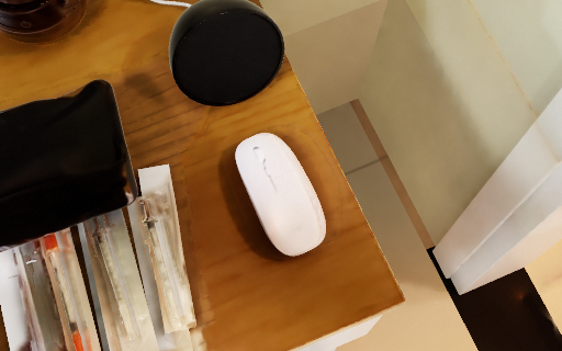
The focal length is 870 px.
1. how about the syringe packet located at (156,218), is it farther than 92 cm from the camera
No.
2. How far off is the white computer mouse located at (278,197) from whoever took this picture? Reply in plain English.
The estimated depth of the white computer mouse located at (278,197) from the camera is 73.9 cm.
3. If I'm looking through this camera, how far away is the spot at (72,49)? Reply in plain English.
The image puts the spot at (72,49) at a depth of 81.1 cm.
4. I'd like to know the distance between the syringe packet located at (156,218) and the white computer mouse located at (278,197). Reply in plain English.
Straight-line distance, the syringe packet located at (156,218) to the white computer mouse located at (278,197): 10.4 cm.
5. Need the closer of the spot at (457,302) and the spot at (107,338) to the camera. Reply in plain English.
Of the spot at (107,338) and the spot at (457,302), the one nearer the lens is the spot at (107,338).
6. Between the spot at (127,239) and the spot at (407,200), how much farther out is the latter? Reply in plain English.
With the spot at (127,239) set to zero depth, the spot at (407,200) sits at 99.7 cm.
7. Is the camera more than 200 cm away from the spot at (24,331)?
No.
